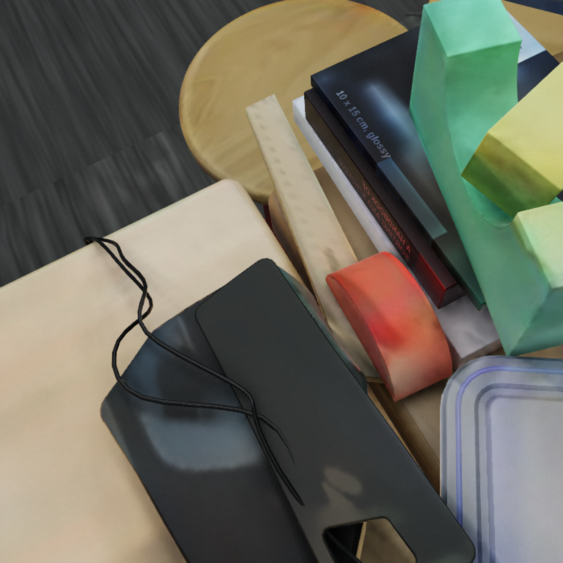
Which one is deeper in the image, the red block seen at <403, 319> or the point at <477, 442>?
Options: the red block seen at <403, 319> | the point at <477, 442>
the red block seen at <403, 319>
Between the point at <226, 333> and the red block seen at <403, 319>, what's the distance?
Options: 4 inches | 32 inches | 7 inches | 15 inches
4 inches
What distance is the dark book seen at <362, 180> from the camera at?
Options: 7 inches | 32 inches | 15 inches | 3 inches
15 inches
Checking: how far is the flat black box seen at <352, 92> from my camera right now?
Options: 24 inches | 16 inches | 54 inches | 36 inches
16 inches
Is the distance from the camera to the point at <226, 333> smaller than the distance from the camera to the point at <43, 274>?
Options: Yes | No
Yes
